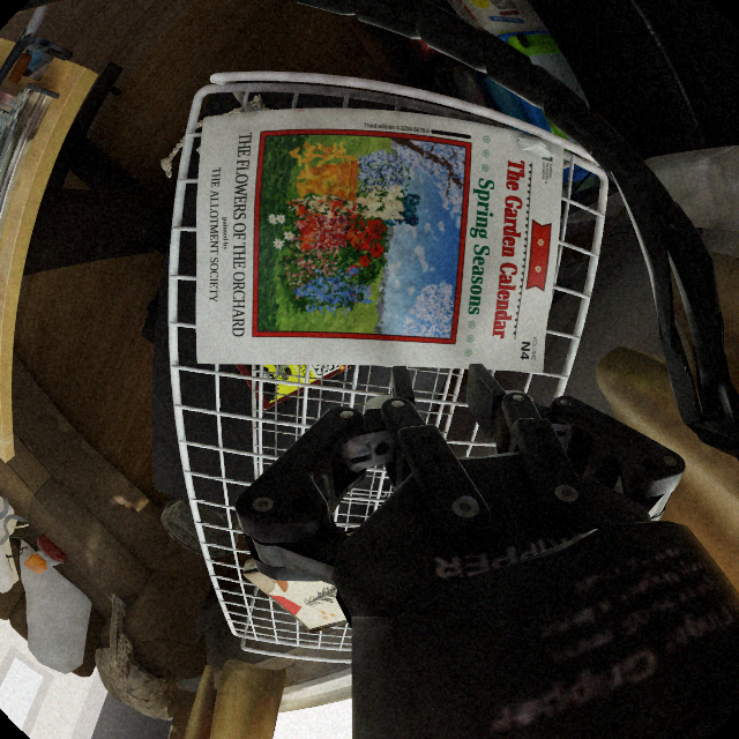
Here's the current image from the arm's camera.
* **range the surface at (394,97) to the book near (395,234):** 7.9 cm
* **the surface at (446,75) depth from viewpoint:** 68.5 cm
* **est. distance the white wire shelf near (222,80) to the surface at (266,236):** 8.9 cm
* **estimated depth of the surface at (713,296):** 4.2 cm
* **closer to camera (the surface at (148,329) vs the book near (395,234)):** the book near (395,234)
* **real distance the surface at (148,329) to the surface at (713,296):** 117.6 cm
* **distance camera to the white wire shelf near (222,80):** 11.8 cm
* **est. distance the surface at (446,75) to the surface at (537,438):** 102.5 cm
